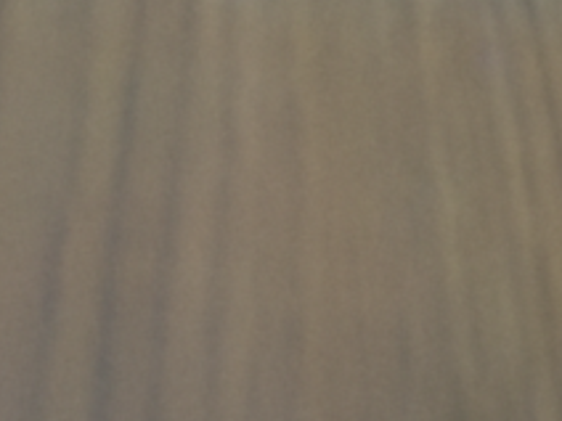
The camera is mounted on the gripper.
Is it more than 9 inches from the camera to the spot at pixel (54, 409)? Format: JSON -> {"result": false}
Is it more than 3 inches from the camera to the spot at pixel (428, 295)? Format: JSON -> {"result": true}
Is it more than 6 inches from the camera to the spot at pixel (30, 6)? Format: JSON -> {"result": true}
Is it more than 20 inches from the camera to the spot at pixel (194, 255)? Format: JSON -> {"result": false}
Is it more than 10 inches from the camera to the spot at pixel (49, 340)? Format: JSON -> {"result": false}
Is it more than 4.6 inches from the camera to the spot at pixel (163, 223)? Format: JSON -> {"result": true}
